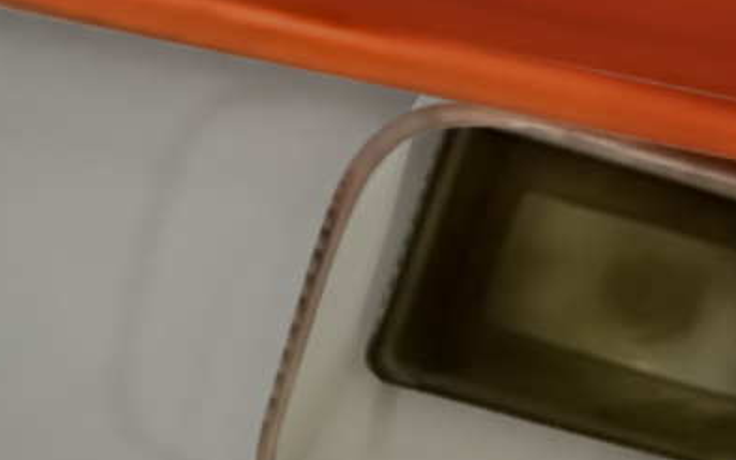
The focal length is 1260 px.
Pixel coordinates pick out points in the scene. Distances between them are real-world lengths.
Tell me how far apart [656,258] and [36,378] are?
0.120 metres

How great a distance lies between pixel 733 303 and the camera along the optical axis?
0.741 ft

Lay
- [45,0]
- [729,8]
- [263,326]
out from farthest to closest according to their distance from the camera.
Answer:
[263,326]
[729,8]
[45,0]

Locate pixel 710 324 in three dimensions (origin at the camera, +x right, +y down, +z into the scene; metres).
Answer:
(0.062, 0.017, 0.228)

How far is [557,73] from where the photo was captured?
170mm

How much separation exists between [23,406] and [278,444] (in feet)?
0.235

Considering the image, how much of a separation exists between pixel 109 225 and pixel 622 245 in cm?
9.3

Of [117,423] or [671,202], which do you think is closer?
[671,202]

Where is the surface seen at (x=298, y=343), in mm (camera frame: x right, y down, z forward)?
(-11, 17, 191)

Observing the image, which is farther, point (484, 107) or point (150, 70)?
point (150, 70)

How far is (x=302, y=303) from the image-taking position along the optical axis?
0.620 ft

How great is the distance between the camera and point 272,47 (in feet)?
0.556

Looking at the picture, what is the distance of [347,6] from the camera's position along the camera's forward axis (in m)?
0.169

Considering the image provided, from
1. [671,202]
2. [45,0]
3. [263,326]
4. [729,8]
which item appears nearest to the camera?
[45,0]

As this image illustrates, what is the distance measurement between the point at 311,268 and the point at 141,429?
0.263ft

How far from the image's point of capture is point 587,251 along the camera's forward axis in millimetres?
223

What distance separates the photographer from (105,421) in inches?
9.81

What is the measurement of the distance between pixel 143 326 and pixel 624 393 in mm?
92

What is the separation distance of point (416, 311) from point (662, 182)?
1.93 inches

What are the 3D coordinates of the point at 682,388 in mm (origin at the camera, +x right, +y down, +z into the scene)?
(58, 29, 233)

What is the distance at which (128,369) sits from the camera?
24.4cm

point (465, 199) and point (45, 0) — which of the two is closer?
point (45, 0)

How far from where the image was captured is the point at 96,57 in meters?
0.219
